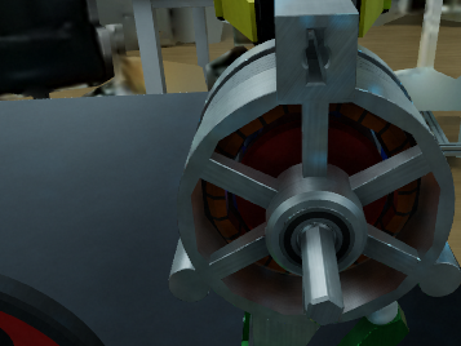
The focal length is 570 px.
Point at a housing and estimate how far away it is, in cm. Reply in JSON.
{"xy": [271, 316], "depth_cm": 22.0}
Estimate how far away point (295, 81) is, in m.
0.171
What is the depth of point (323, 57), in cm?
17.6
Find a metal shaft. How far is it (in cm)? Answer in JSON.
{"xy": [315, 264], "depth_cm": 16.7}
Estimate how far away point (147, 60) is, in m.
1.908
